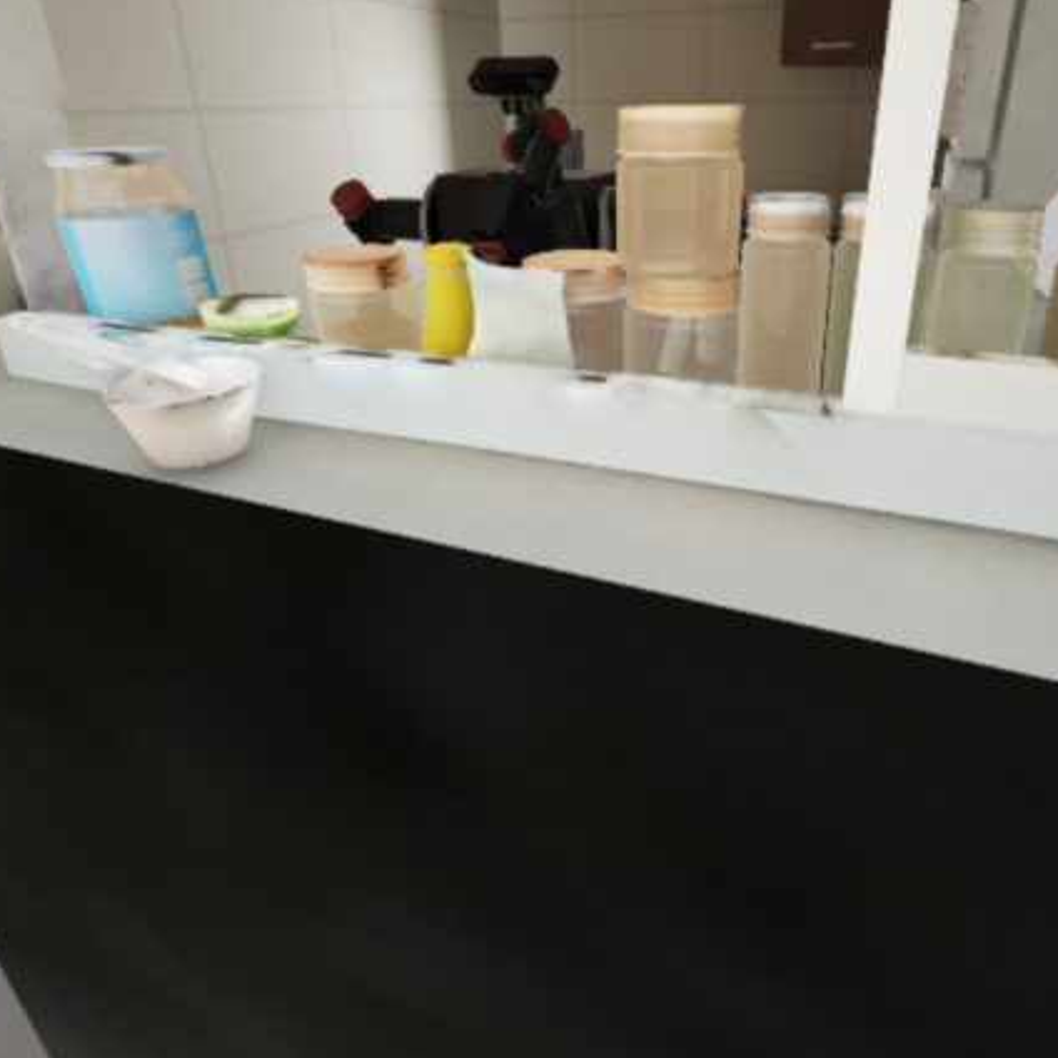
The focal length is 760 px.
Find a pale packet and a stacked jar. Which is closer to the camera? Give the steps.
Pale packet: at (527, 300), depth ≈ 41.9 cm
Stacked jar: at (660, 145), depth ≈ 35.7 cm
Compare the depths: 35.7 < 41.9
Answer: stacked jar
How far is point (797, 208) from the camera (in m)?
0.351
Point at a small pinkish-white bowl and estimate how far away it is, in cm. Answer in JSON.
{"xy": [225, 400], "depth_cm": 40.4}
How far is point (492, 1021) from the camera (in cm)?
49.0
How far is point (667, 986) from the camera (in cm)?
40.7
